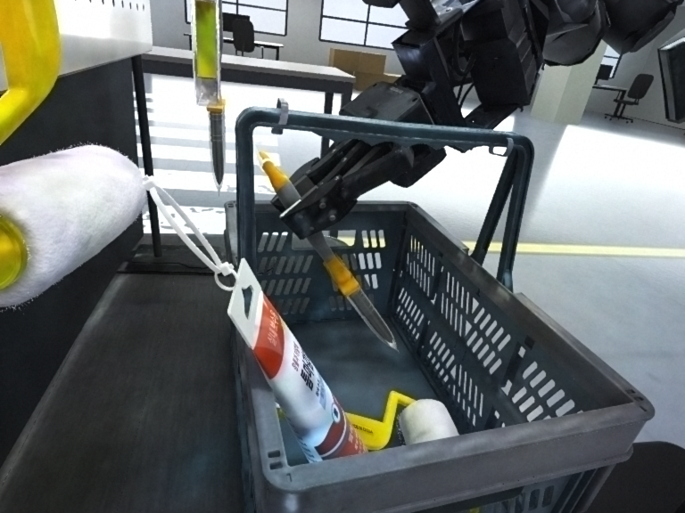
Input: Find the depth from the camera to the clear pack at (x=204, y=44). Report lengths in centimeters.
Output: 27.0 cm
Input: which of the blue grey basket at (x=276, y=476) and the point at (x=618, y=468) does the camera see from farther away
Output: the point at (x=618, y=468)
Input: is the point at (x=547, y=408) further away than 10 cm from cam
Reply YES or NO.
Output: YES
